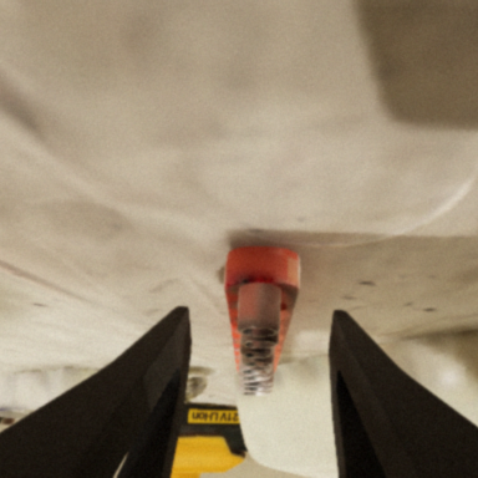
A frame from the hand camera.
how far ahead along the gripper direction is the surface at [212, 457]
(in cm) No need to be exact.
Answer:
Projected onto the approach axis, the distance from the fingertips to the surface at [212, 457] comes to 14 centimetres.
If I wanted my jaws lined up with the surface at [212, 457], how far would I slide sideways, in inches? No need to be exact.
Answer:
The arm's lateral step to align the jaws with the surface at [212, 457] is 2 inches left.
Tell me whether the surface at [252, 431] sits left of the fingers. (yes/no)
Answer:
Yes.
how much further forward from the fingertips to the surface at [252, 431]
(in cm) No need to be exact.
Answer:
Along the tool axis, the surface at [252, 431] sits beyond the tool tip by 7 centimetres.
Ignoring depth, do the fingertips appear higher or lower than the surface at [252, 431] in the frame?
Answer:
In the frame, the fingertips appear higher than the surface at [252, 431].
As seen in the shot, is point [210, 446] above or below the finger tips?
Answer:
Point [210, 446] appears below the finger tips in the shot.
